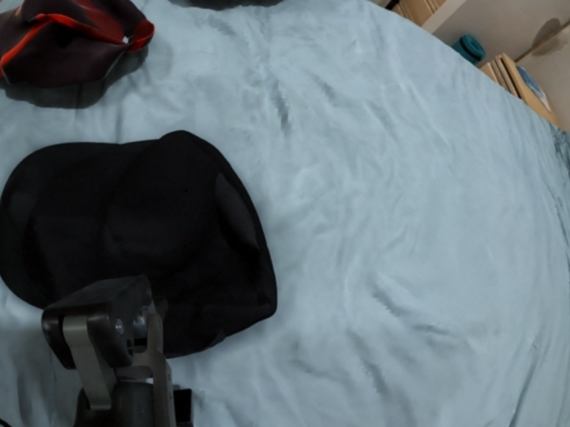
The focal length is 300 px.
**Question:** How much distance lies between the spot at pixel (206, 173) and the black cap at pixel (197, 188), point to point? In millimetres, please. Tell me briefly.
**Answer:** approx 23 millimeters

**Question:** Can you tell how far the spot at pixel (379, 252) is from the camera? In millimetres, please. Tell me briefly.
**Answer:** Its depth is about 343 millimeters.

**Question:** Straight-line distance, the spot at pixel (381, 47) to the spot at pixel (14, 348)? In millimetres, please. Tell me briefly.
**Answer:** Straight line: 689 millimeters.

